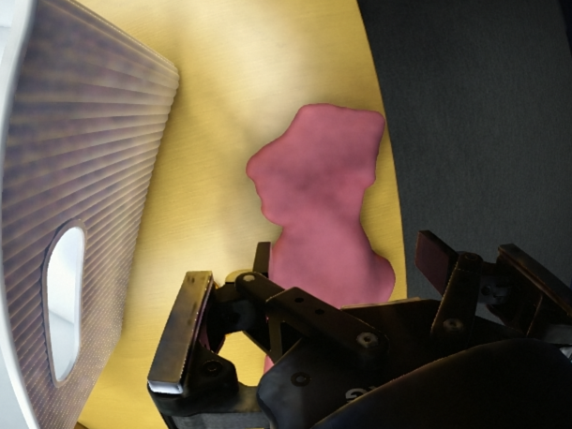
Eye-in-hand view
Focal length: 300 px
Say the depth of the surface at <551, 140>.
Approximately 0.943 m

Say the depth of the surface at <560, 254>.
Approximately 1.124 m

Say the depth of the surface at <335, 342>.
Approximately 0.075 m

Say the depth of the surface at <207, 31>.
Approximately 0.182 m

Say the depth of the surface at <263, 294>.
Approximately 0.105 m

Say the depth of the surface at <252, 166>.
Approximately 0.198 m

